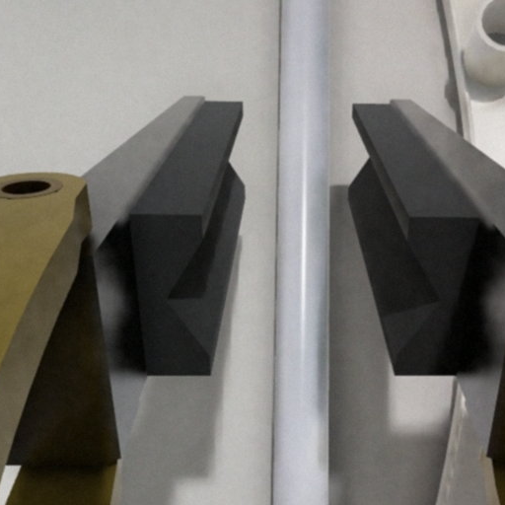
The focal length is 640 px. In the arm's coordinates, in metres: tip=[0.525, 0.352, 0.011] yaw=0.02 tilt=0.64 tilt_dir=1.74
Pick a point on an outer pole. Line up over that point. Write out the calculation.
Outer pole: pixel (305, 18)
Spot straight below the gripper: (302, 175)
Offset right in the picture ≈ 0.000 m
Offset up in the picture ≈ 0.039 m
Picture right, in the arm's axes = (cos(yaw), sin(yaw)) = (cos(0.02), sin(0.02)) = (1.000, 0.020)
Picture up, in the arm's axes = (-sin(yaw), cos(yaw)) = (-0.020, 1.000)
Move = offset right × picture right + offset up × picture up = 0.000 × (1.000, 0.020) + 0.039 × (-0.020, 1.000) = (-0.001, 0.039) m
New position = tip + move = (0.525, 0.352) + (-0.001, 0.039) = (0.524, 0.391) m
Distance to move = √((-0.001)² + 0.039²) = 0.039 m
Already lined up (within 0.02 m)? 0.039 ≥ 0.02, so no
